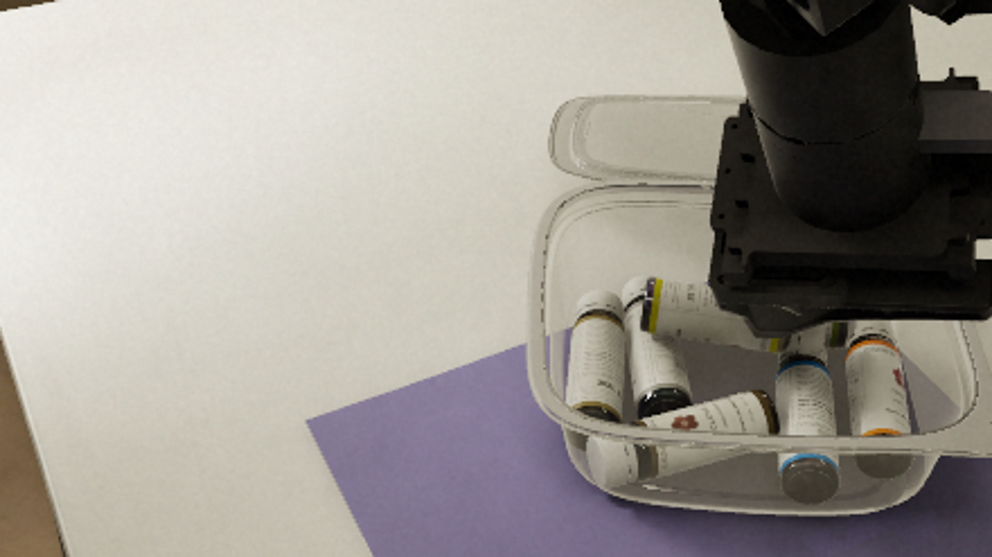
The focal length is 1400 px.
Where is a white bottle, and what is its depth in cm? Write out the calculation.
Pixel: (884, 413)
Edge pixels: (848, 388), (903, 383)
Size in the image = sqrt((903 - 848)^2 + (388 - 383)^2) = 55 px
Real size: about 2.3 cm
Depth = focal length * real size / size in the image = 1400 * 2.3 / 55 = 58.5 cm
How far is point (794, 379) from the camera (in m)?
0.593
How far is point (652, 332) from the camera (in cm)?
60.5
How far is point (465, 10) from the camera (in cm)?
89.1
